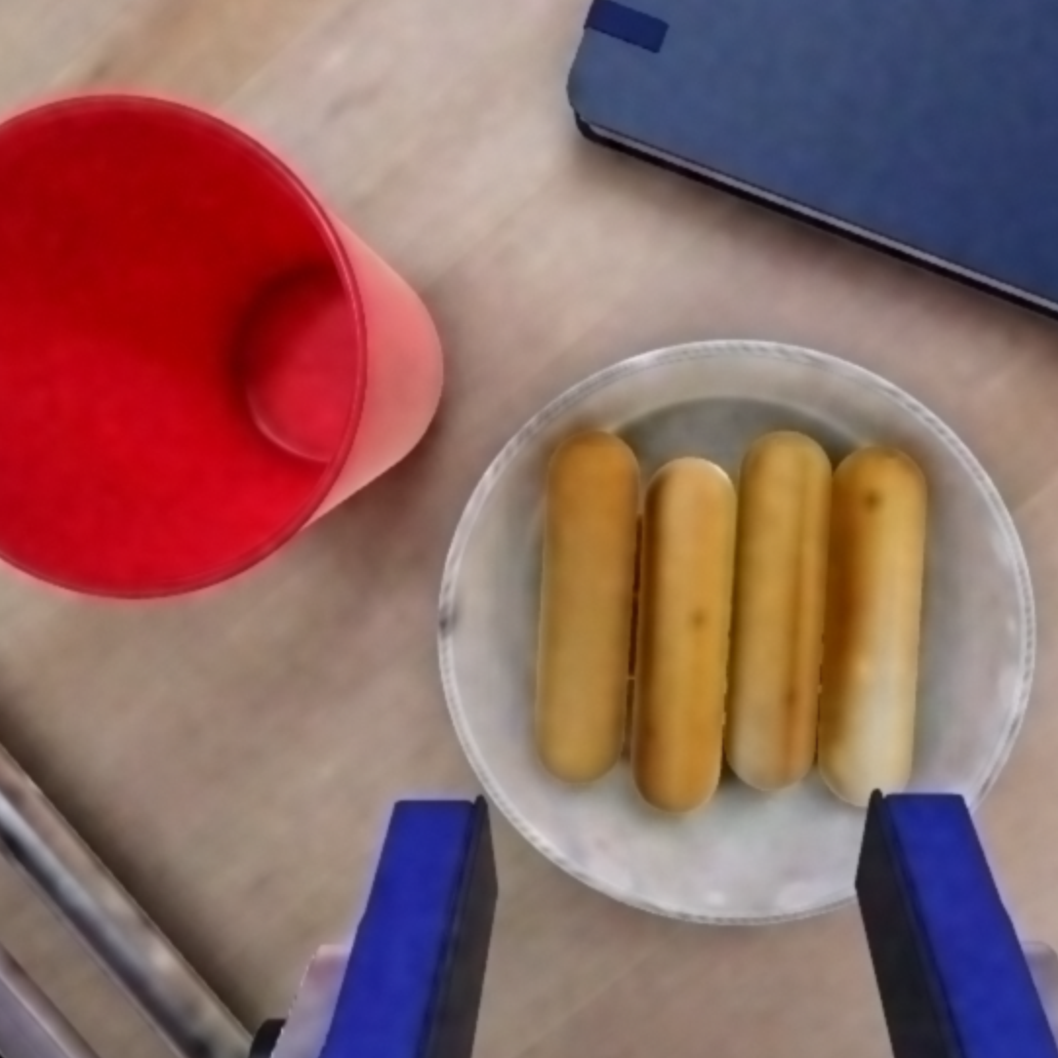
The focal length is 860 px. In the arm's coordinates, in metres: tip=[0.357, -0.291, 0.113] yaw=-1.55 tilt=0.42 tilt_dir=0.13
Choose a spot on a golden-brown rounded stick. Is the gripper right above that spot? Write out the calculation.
Golden-brown rounded stick: at (754, 725)
Going straight down, the gripper lands at: (681, 695)
Offset right in the picture ≈ 0.015 m
Offset up in the picture ≈ -0.006 m
Picture right, in the arm's axes = (cos(yaw), sin(yaw)) = (cos(-1.55), sin(-1.55)) = (0.021, -1.000)
Picture up, in the arm's axes = (-sin(yaw), cos(yaw)) = (1.000, 0.021)
Move = offset right × picture right + offset up × picture up = 0.015 × (0.021, -1.000) + (-0.006) × (1.000, 0.021) = (-0.006, -0.015) m
New position = tip + move = (0.357, -0.291) + (-0.006, -0.015) = (0.351, -0.306) m
Length of the move = √((-0.006)² + (-0.015)²) = 0.016 m
Lined up (within 0.02 m)? 0.016 < 0.02, so yes
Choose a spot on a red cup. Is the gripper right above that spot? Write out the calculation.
Red cup: at (244, 358)
Going straight down, the gripper lands at: (681, 695)
Offset right in the picture ≈ -0.108 m
Offset up in the picture ≈ 0.068 m
Picture right, in the arm's axes = (cos(yaw), sin(yaw)) = (cos(-1.55), sin(-1.55)) = (0.021, -1.000)
Picture up, in the arm's axes = (-sin(yaw), cos(yaw)) = (1.000, 0.021)
Move = offset right × picture right + offset up × picture up = -0.108 × (0.021, -1.000) + 0.068 × (1.000, 0.021) = (0.066, 0.109) m
New position = tip + move = (0.357, -0.291) + (0.066, 0.109) = (0.423, -0.182) m
Length of the move = √(0.066² + 0.109²) = 0.127 m
Lined up (within 0.02 m)? 0.127 ≥ 0.02, so no
